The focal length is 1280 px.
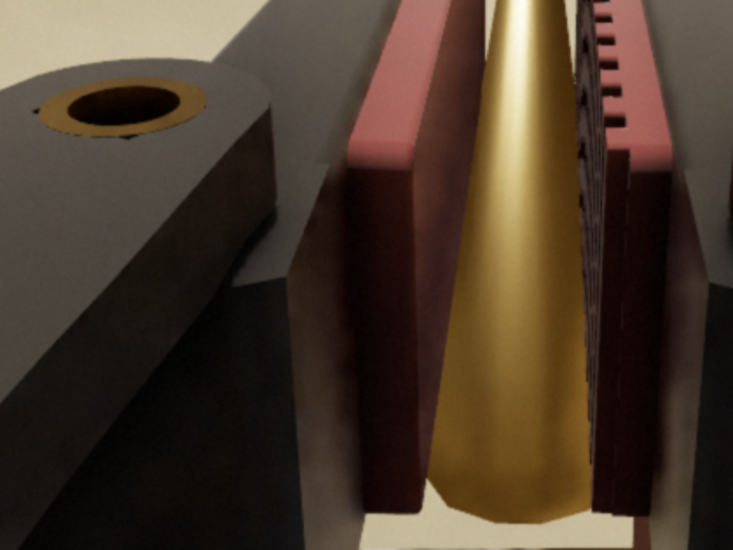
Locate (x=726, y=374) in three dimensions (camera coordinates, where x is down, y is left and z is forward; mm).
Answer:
(4, -13, 45)

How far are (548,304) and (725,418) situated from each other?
6.7cm

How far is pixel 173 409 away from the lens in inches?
1.89

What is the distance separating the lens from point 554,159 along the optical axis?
11.7 centimetres

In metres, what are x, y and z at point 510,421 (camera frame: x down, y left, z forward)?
(0.012, -0.012, 0.110)

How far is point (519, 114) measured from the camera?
0.118 m

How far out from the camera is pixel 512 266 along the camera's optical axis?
114mm

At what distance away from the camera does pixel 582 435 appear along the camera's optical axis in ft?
0.360

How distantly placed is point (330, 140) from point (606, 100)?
1.5 cm

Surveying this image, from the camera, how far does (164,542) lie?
0.168ft

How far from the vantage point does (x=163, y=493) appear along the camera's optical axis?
5.0cm

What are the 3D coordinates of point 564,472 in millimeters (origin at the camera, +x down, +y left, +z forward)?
(17, -17, 109)

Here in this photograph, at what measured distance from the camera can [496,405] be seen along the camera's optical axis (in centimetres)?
11.1

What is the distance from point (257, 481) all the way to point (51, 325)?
0.66 inches

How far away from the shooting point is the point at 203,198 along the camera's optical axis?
0.043 m
